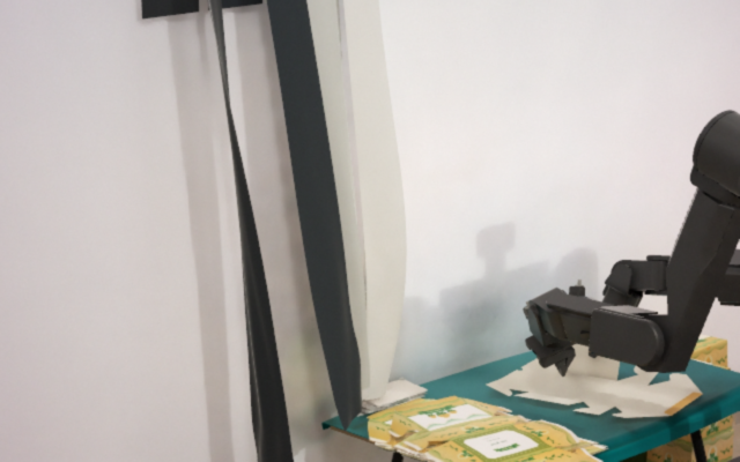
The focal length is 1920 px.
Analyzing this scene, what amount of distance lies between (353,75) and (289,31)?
7.35 inches

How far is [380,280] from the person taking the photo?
359.8 cm

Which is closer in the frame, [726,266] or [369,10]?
[726,266]

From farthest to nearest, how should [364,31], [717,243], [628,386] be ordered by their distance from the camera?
[628,386] > [364,31] > [717,243]

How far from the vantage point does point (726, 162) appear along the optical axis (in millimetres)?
3172

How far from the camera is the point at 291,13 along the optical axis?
11.034ft

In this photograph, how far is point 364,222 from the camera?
355.7 centimetres

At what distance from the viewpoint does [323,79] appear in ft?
11.26

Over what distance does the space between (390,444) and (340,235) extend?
0.39m

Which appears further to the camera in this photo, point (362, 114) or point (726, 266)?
point (362, 114)

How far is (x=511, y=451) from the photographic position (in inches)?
132.44

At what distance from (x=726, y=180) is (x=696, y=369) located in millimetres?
784

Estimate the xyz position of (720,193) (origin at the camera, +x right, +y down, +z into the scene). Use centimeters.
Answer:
(58.8, -6.3, 321.1)

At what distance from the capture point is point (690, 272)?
10.682 feet

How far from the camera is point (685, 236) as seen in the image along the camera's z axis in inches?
128.57

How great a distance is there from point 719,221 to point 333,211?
0.70 m

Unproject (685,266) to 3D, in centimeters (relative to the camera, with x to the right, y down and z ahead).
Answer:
(53.7, 6.0, 326.6)
